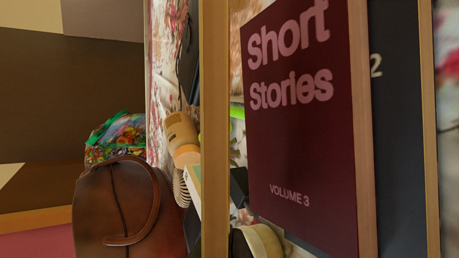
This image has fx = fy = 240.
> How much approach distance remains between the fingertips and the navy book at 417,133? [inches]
1.8 in
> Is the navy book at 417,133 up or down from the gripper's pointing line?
Up
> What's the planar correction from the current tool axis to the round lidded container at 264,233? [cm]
Right: 3.9 cm, down: 11.8 cm
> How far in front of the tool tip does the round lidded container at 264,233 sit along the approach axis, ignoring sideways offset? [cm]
12.7 cm
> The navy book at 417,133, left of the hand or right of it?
Right
